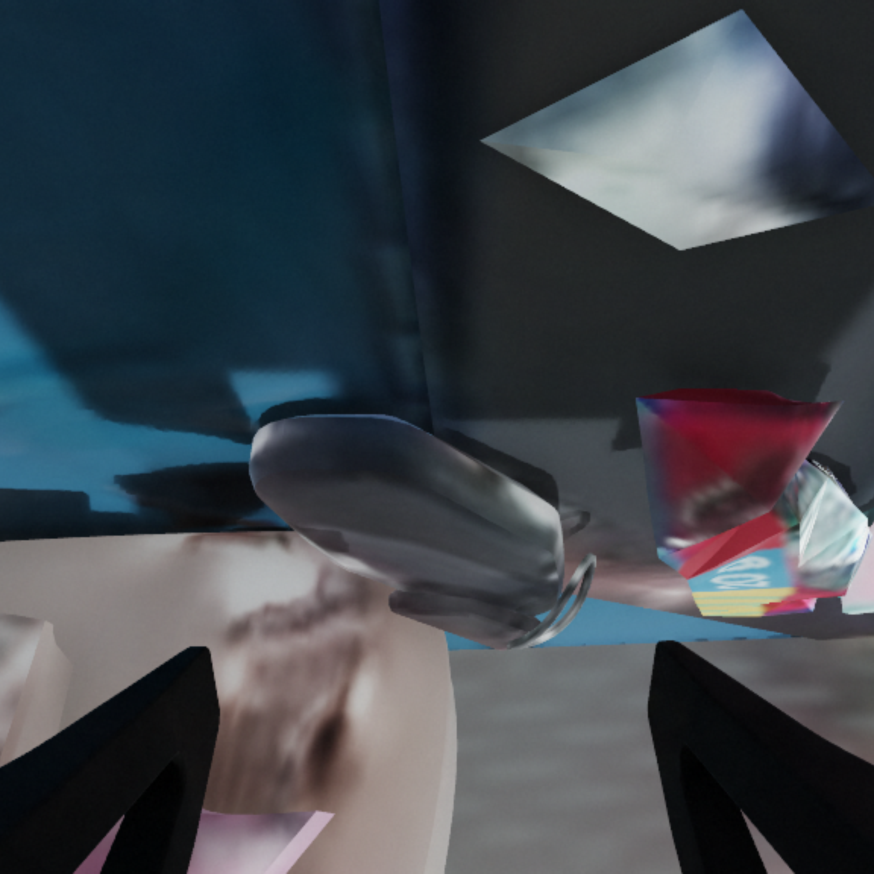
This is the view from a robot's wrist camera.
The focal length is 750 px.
**Question:** The candy wrapper at (729, 442), left or right of the fingertips, and how much in millimeters?
**Answer:** That's 42 mm to the right.

**Question:** The point at (603, 594), left or right of the fingertips, and how much in millimeters?
**Answer:** That's 53 mm to the right.

**Question:** I'd like the distance from the camera to the candy wrapper at (729, 442). Answer in millimeters.
**Answer:** Roughly 106 mm from the viewpoint.

**Question:** Along the tool's pointing axis, how far past the tip is the point at (603, 594) in millimeters?
**Answer:** Around 111 mm to go.

**Question:** Homework: given the wrist camera view, must the robot's hand move up or down to point directly at the candy wrapper at (729, 442)?
**Answer:** Up, in the camera frame.

